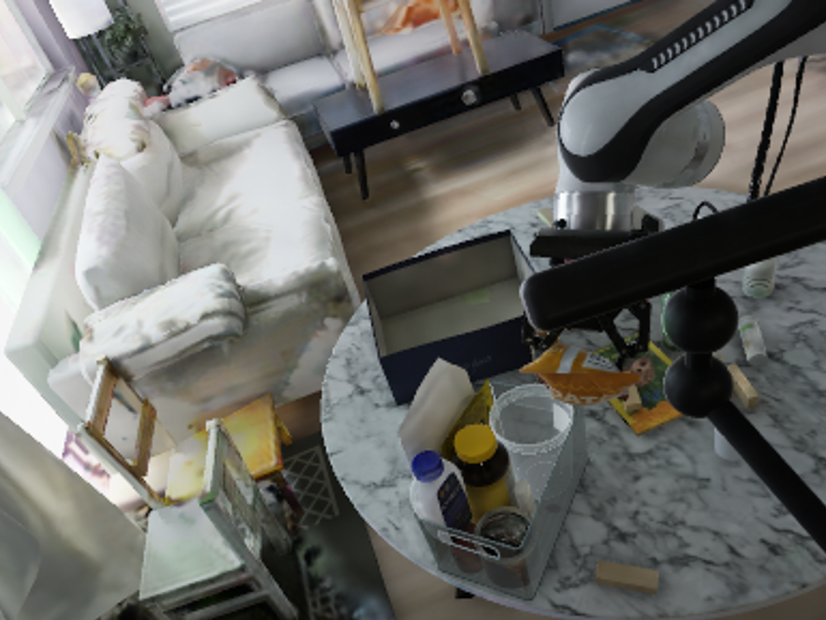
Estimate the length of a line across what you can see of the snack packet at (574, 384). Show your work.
True size ≈ 6.6 cm
Endpoints: (565, 403), (591, 351)
Size in pixels = √((591 − 565)² + (403 − 351)²) = 58 px
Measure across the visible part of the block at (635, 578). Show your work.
True size ≈ 7.4 cm
Endpoints: (596, 571), (658, 583)
Size in pixels = √((658 − 596)² + (583 − 571)²) = 63 px
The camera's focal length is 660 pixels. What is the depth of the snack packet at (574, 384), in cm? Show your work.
Distance = focal length × true size ÷ size in pixels = 660 × 6.6 ÷ 58 = 75.1 cm
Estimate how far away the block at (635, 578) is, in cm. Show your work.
Distance = focal length × true size ÷ size in pixels = 660 × 7.4 ÷ 63 = 77.5 cm
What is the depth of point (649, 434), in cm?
99.9
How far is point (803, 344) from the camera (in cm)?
105.9
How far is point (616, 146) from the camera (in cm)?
58.3
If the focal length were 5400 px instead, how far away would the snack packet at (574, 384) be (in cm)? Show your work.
Distance = focal length × true size ÷ size in pixels = 5400 × 6.6 ÷ 58 = 614.5 cm
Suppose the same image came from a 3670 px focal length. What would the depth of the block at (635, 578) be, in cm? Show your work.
Distance = focal length × true size ÷ size in pixels = 3670 × 7.4 ÷ 63 = 431.1 cm
